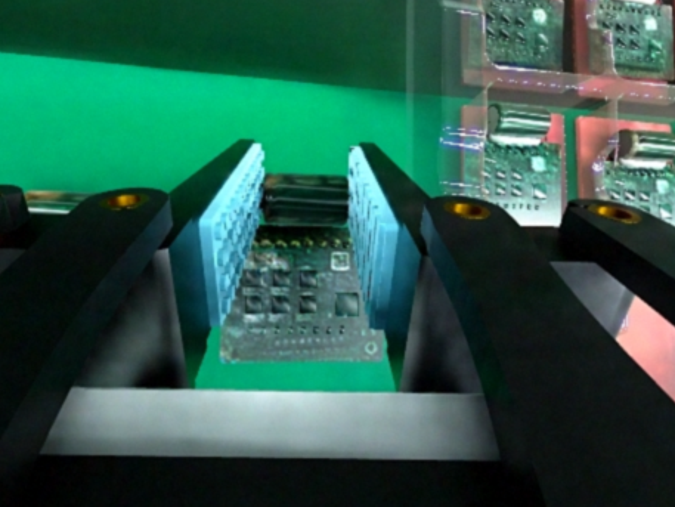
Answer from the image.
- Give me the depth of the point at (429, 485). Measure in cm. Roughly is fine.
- approx. 2cm
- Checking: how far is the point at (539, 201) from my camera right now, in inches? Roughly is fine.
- approx. 7in
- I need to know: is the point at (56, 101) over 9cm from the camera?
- yes
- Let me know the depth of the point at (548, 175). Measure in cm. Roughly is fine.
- approx. 19cm
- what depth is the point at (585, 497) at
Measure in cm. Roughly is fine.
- approx. 2cm
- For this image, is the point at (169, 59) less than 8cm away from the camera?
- no
